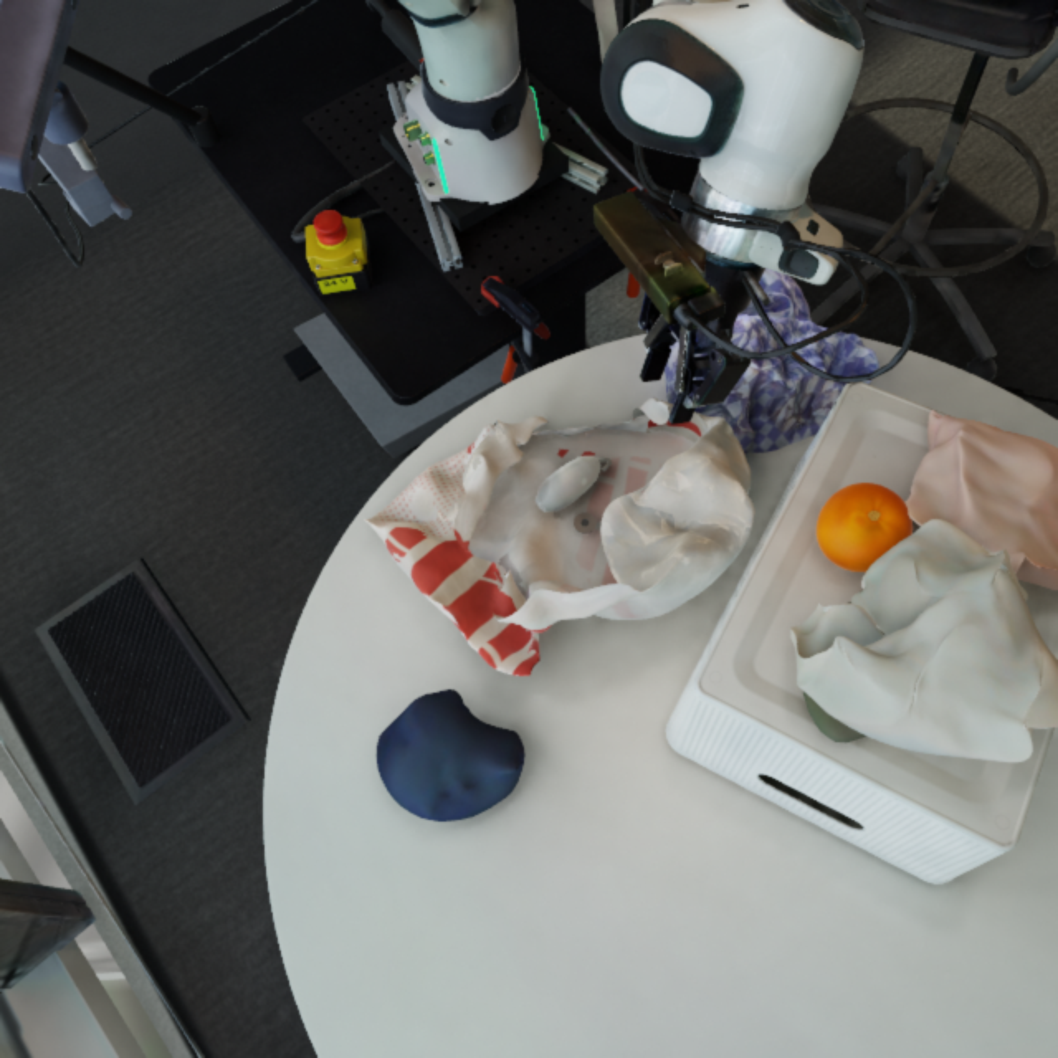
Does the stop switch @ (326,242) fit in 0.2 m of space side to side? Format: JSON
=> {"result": true}
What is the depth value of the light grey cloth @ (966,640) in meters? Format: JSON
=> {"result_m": 0.649}
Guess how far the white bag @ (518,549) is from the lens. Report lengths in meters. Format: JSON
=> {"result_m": 0.956}
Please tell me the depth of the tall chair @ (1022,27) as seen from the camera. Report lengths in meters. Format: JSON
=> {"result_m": 1.429}
